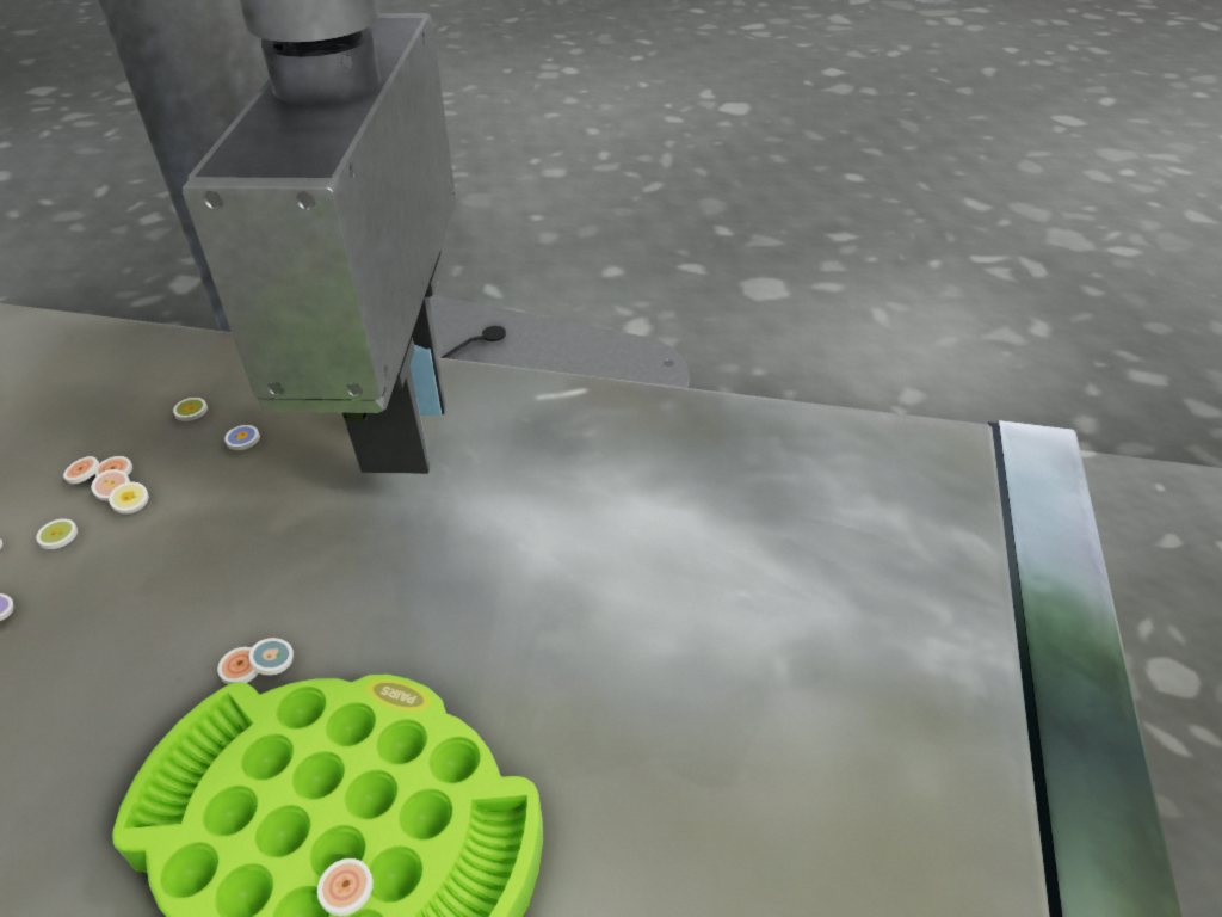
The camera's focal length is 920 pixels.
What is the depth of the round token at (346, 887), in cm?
30.1
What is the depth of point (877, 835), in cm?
32.5
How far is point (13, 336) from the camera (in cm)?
56.1
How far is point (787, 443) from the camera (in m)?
0.48
